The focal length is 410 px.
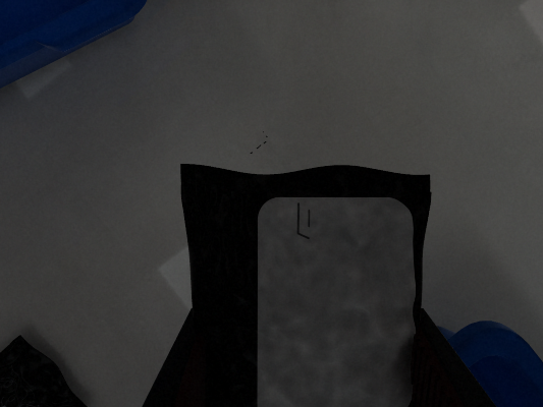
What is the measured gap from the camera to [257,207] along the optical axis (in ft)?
0.439

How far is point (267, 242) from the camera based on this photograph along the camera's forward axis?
0.428ft

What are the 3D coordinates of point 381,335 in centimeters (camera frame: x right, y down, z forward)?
(3.3, 4.0, 12.4)

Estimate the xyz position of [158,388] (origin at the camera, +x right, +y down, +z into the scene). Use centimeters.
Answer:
(-2.9, 4.8, 10.7)

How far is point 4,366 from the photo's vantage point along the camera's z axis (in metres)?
0.316

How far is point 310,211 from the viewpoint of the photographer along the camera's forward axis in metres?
0.133

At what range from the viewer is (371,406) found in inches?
5.01

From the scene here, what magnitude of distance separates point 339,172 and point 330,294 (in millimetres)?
40

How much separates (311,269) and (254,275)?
0.059 ft

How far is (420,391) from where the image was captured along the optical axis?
0.406 ft

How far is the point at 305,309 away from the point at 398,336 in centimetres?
3.1

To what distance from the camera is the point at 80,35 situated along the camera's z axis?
0.235 m

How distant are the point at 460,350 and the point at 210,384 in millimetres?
170

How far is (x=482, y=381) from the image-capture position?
321 millimetres

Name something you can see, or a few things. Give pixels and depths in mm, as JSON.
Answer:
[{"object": "black packet", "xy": [319, 252], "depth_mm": 128}]
